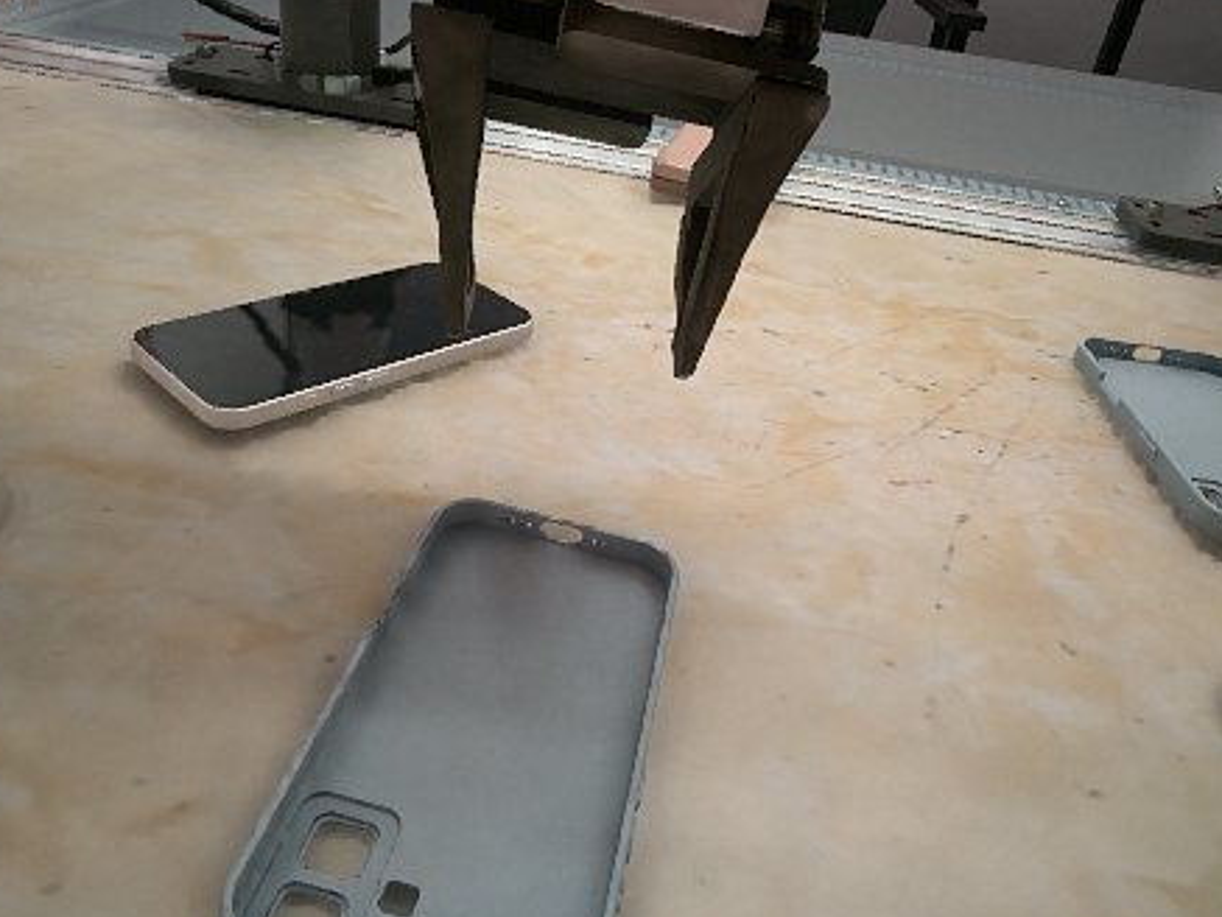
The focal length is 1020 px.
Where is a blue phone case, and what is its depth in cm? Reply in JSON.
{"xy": [446, 697], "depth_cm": 25.3}
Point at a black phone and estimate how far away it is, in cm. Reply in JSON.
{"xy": [289, 376], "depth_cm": 36.0}
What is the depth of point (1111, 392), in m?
0.429
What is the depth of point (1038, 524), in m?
0.355
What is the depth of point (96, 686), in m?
0.248
